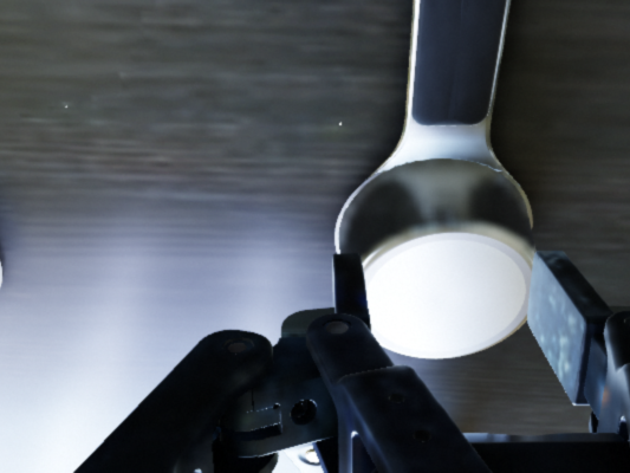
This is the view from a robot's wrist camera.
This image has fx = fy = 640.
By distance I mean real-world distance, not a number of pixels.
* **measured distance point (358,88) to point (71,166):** 4.1 inches
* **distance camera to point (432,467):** 3.2 inches
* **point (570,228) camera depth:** 9.5 inches
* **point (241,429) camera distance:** 4.7 inches
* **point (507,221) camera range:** 8.0 inches
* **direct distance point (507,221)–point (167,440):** 5.6 inches
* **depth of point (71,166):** 9.0 inches
